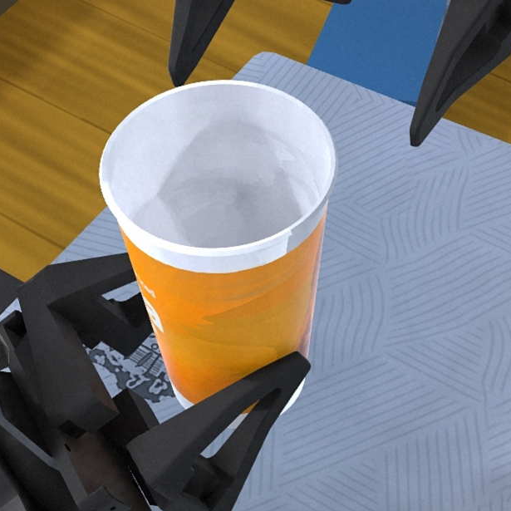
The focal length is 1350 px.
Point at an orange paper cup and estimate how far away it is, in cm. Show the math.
Pixel: (240, 176)
Edge pixels: (132, 266), (330, 194)
Size in the image = √((330 - 132)² + (266 - 194)²) = 211 px
Physical size ≈ 8.0 cm
Distance from the camera = focal length × physical size / size in the image = 1350 × 8.0 / 211 = 51.2 cm
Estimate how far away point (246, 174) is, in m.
0.547
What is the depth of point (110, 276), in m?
0.565
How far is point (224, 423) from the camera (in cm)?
52.7
